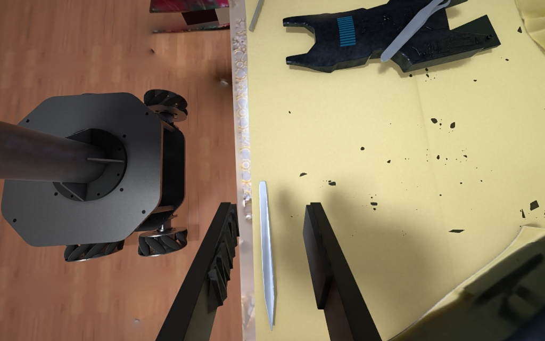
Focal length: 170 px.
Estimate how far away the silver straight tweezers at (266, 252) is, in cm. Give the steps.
Real size ≈ 15.4 cm
Endpoints: (262, 181), (271, 330)
Apparent size = √((271 − 262)² + (330 − 181)²) = 149 px
Depth = focal length × real size ÷ apparent size = 170 × 15.4 ÷ 149 = 17.6 cm
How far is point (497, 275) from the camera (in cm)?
17.1
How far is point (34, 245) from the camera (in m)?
0.54
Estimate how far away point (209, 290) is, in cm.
6.8
